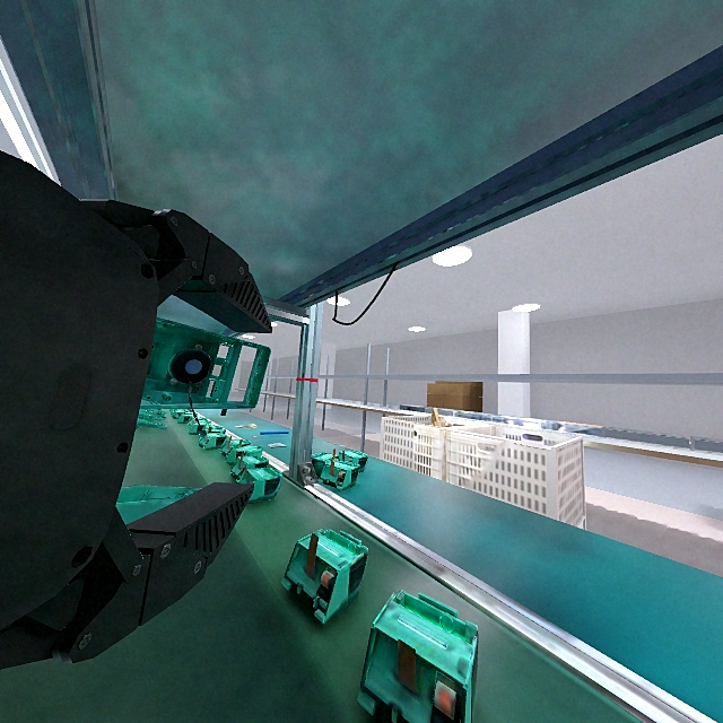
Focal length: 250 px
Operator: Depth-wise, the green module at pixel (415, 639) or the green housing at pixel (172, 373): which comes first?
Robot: The green module
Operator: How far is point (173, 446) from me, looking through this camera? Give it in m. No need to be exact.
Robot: 0.87 metres
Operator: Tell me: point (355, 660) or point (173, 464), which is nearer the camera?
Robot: Point (355, 660)
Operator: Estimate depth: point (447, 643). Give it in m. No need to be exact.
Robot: 0.19 metres
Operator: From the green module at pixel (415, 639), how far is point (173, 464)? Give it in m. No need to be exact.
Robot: 0.75 metres
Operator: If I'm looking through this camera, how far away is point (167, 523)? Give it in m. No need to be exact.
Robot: 0.11 metres
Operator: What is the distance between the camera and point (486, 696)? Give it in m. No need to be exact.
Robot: 0.20 metres
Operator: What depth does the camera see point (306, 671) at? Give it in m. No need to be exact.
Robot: 0.21 metres
